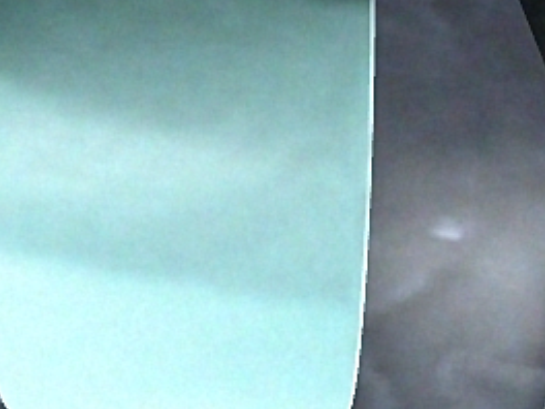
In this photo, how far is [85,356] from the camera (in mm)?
115

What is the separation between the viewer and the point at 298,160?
4.17 inches

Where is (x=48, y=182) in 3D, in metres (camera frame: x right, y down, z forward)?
(-0.017, -0.002, 0.106)

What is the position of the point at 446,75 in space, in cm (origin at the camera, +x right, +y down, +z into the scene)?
(2.2, -1.6, 17.4)

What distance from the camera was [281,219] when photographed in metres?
0.11

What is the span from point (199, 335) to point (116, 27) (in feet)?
0.09

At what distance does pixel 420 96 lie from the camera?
0.18 metres

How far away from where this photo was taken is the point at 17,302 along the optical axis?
0.365 ft

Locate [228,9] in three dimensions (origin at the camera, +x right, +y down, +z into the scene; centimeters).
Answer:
(-0.3, -1.5, 10.5)

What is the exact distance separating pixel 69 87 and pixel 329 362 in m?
0.03

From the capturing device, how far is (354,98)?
0.11 meters

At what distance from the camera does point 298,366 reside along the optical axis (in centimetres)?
11.6

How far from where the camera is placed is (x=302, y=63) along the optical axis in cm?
10.5

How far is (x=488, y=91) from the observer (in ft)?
0.57
